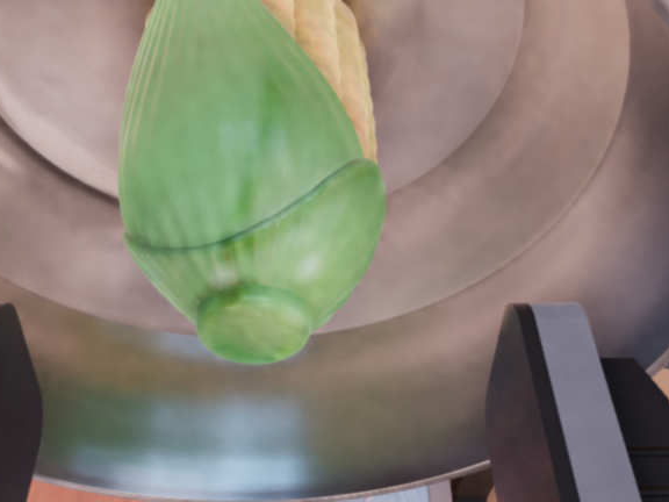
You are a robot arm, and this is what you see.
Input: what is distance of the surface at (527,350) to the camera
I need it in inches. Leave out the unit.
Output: 3.6
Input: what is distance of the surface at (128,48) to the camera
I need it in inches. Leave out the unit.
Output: 5.7
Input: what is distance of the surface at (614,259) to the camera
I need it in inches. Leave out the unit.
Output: 5.4
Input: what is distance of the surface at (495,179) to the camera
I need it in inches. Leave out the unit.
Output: 6.4
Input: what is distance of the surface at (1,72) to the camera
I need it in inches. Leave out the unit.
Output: 5.8
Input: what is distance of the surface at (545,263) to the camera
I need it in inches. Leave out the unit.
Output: 6.0
